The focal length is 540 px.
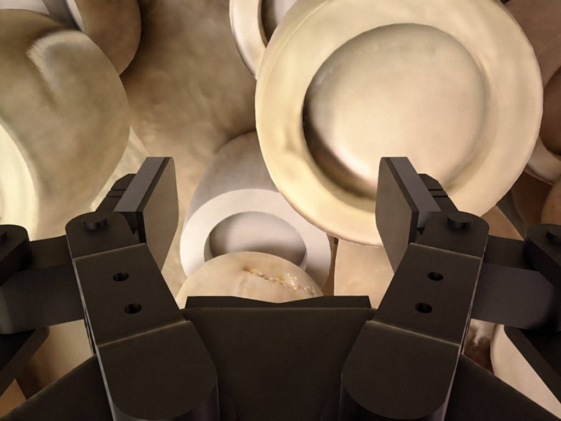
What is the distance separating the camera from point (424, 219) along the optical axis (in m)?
0.119

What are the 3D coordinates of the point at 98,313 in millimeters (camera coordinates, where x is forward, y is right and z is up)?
(76, -26, -15)

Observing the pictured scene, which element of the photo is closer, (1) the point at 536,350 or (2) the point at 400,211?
(1) the point at 536,350

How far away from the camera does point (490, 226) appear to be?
0.316 metres

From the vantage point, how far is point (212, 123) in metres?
0.524

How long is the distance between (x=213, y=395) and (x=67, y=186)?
253 millimetres

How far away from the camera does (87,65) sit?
32.7 centimetres

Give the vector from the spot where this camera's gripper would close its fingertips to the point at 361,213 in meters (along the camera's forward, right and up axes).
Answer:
(0.103, 0.040, -0.007)

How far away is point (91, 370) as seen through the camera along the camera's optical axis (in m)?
0.074

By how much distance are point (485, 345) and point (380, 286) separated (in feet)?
0.258

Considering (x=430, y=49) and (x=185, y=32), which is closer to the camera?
(x=430, y=49)

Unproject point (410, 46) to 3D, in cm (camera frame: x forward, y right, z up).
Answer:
(24.0, 5.8, 7.3)

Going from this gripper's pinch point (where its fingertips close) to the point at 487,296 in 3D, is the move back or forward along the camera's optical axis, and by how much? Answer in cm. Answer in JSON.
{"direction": "back", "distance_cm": 4.4}

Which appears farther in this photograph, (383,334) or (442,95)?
(442,95)

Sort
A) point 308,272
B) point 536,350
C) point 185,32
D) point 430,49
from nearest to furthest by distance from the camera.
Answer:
point 536,350 → point 430,49 → point 308,272 → point 185,32

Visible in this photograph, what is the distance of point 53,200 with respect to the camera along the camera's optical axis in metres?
0.279

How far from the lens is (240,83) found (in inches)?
19.88

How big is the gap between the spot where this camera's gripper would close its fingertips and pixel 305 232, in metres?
0.270

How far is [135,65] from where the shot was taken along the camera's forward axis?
502 millimetres

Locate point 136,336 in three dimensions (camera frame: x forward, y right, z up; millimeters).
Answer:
(69, -18, -16)

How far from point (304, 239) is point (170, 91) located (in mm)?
203

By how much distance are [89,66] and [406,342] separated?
311 millimetres

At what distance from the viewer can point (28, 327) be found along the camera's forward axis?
0.359ft

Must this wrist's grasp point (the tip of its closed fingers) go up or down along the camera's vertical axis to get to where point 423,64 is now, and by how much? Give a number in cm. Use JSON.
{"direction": "up", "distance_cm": 6.0}

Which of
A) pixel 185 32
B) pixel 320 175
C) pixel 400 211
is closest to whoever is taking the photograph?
pixel 400 211

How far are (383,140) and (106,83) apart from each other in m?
0.186
